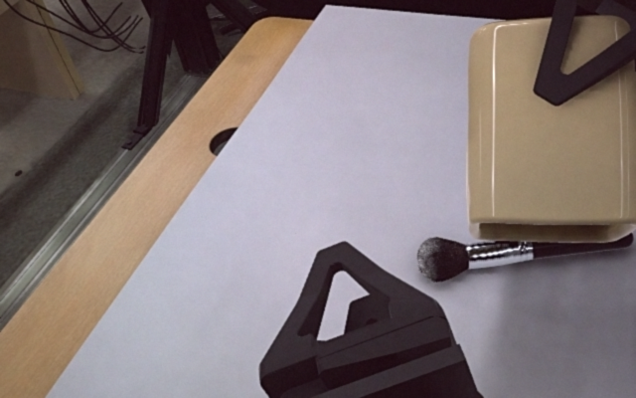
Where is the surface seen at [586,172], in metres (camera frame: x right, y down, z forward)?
(0.128, -0.013, 0.303)

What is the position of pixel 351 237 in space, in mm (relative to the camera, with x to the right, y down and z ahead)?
(28, 33, 543)

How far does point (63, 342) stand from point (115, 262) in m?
0.087

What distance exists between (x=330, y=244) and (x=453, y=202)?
11.4 centimetres

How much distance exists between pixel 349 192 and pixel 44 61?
149.3 centimetres

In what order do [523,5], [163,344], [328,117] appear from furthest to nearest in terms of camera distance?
1. [523,5]
2. [328,117]
3. [163,344]

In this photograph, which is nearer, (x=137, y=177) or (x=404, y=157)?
(x=404, y=157)

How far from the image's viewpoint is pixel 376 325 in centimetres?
21.4

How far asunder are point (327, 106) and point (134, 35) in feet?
5.297

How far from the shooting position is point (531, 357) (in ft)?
1.456

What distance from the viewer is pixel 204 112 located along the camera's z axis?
0.733m

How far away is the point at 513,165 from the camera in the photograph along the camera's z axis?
1.021ft

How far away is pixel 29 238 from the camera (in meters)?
1.493

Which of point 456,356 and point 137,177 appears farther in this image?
point 137,177

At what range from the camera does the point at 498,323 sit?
46.6cm

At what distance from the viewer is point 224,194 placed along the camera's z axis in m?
0.601

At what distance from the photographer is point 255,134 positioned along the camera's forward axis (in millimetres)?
657

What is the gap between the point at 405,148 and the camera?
611mm

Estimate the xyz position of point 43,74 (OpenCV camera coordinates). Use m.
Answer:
(-0.790, -0.359, 1.831)

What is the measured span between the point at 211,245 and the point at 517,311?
0.854 feet

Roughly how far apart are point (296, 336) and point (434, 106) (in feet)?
1.512

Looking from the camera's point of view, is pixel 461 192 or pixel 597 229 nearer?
pixel 597 229

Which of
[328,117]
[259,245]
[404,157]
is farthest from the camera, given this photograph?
[328,117]
